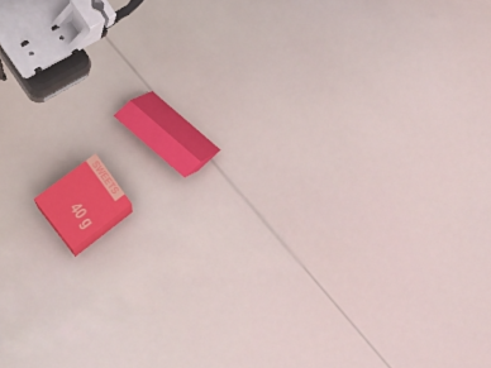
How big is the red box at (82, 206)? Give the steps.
Physical span ≈ 6.4 cm
Opposite edges: (53, 228), (116, 181)
Apparent span = √((116 − 53)² + (228 − 181)²) = 79 px
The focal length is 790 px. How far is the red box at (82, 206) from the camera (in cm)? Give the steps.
Depth = focal length × physical span ÷ apparent span = 790 × 6.4 ÷ 79 = 64.0 cm
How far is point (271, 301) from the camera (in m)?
0.671
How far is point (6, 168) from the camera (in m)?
0.673
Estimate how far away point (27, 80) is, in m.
0.456
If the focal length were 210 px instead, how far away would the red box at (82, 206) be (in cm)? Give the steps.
Depth = focal length × physical span ÷ apparent span = 210 × 6.4 ÷ 79 = 17.0 cm
